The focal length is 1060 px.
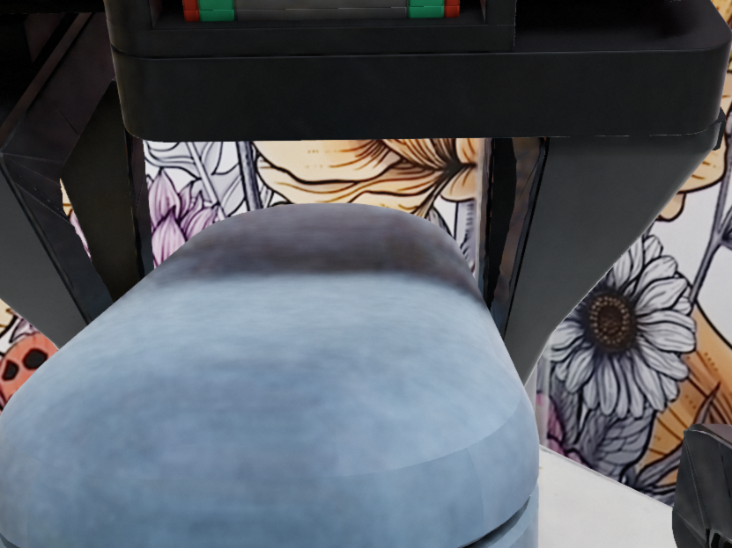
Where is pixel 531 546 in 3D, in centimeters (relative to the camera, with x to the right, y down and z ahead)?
(1.7, 2.8, 10.9)

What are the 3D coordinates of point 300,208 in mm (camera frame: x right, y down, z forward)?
(-14, -14, 221)

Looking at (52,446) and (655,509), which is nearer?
(52,446)

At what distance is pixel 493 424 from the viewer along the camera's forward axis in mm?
104

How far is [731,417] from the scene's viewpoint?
56.9cm

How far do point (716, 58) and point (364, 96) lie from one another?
3.9cm

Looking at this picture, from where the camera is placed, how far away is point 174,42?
0.381 feet

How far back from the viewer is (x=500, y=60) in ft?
0.383

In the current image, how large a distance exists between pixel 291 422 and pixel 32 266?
65mm

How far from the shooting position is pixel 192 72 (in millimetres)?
118

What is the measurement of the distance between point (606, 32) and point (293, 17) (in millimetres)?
36

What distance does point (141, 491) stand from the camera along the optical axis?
9.2cm

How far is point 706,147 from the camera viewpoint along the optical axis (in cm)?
12.4

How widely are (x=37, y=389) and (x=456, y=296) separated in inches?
2.33

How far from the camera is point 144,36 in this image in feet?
0.380

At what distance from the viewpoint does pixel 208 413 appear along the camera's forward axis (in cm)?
9.6

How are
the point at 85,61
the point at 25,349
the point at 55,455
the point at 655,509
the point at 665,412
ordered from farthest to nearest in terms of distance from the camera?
the point at 665,412, the point at 25,349, the point at 655,509, the point at 85,61, the point at 55,455

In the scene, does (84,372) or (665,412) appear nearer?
(84,372)

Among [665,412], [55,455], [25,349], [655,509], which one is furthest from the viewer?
[665,412]

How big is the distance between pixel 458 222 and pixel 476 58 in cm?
55.5

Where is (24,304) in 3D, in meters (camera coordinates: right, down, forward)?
(-0.050, 0.004, 0.154)

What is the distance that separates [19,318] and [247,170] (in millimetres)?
145

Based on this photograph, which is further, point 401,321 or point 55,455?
point 401,321
